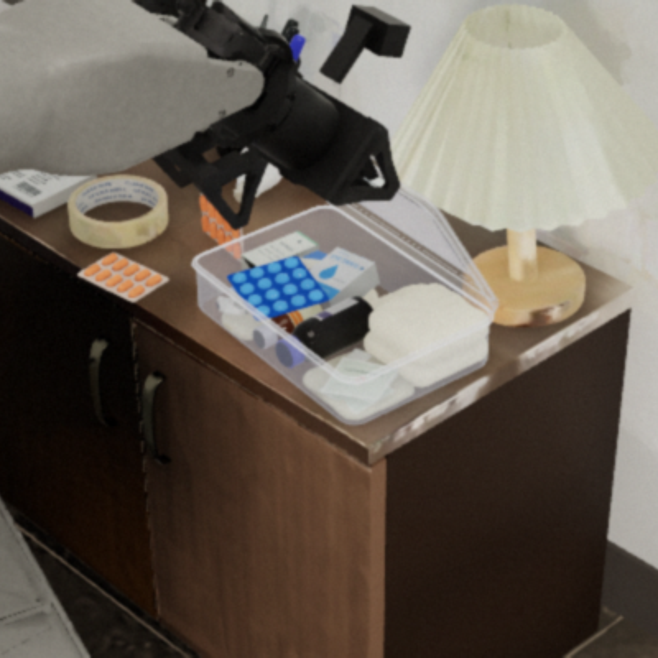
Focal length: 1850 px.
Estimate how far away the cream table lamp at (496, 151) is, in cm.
151.7
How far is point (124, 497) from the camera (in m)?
1.79
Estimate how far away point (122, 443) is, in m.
1.75
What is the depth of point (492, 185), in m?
1.43
